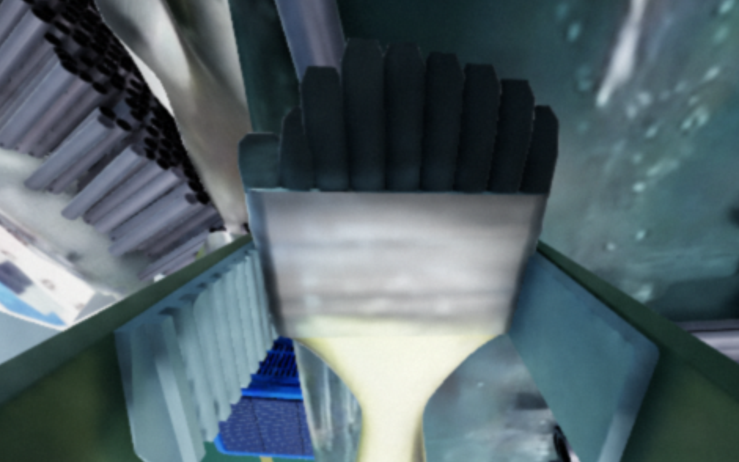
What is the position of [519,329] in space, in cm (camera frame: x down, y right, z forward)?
(2.3, 3.5, 6.8)

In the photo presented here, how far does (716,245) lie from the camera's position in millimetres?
119

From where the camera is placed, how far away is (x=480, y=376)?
0.551ft

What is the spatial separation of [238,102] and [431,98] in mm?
600

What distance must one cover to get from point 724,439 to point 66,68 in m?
0.50

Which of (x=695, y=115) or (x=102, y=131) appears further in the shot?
(x=102, y=131)

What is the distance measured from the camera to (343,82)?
2.31 inches

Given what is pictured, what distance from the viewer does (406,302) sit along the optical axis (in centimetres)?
7.0

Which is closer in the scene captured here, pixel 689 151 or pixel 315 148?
pixel 315 148

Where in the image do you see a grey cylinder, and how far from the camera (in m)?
[33, 102], 0.373 m

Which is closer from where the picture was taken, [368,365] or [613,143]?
[368,365]

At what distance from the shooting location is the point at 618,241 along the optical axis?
12.3cm

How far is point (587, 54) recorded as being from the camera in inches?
3.84

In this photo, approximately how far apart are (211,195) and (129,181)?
0.10 meters

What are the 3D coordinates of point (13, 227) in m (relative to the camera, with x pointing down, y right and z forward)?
(0.001, -0.383, 0.391)

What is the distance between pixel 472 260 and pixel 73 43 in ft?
1.66

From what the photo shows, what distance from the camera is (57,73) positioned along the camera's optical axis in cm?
35.6

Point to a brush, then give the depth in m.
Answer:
[362, 206], 0.061 m

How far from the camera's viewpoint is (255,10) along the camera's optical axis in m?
0.10
